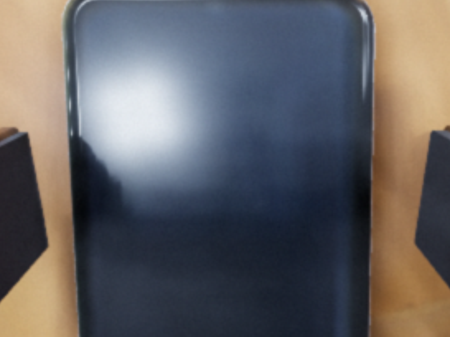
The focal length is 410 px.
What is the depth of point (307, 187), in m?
0.109
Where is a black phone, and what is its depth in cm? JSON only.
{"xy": [182, 336], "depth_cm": 11.3}
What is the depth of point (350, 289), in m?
0.112
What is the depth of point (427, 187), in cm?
9.2
